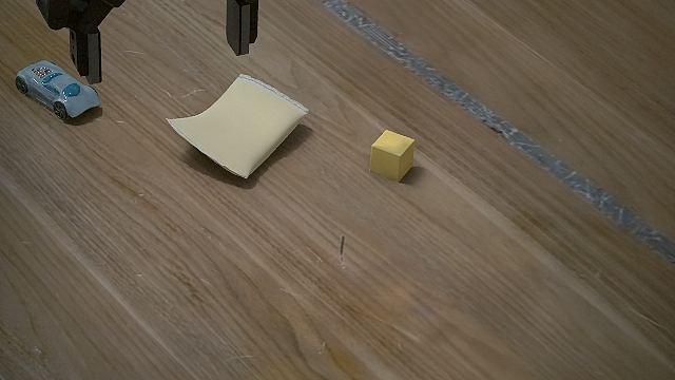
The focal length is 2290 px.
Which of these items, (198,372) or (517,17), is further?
(517,17)

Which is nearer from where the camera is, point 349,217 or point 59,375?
point 59,375

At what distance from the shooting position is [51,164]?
5.643 feet

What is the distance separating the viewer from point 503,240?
1681mm

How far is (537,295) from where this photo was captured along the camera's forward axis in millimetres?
1633

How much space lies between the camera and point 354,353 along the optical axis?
157.0cm

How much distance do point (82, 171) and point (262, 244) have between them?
0.514ft

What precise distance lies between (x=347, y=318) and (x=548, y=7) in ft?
1.48

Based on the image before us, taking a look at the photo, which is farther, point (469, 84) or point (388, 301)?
point (469, 84)

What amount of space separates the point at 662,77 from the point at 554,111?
0.11 metres

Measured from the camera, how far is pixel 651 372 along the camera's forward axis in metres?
1.57

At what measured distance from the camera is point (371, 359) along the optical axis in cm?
156.6

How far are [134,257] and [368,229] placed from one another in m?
0.17

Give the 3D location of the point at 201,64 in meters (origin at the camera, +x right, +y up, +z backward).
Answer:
(-0.109, 0.100, -1.838)

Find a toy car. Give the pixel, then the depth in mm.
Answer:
(55,89), 1765 mm

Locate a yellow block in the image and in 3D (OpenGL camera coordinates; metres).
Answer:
[388,149], at (0.038, 0.030, -1.719)

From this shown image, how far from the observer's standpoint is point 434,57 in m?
1.87

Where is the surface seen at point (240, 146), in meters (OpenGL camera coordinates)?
(-0.073, 0.033, -1.723)

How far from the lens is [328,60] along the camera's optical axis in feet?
6.08
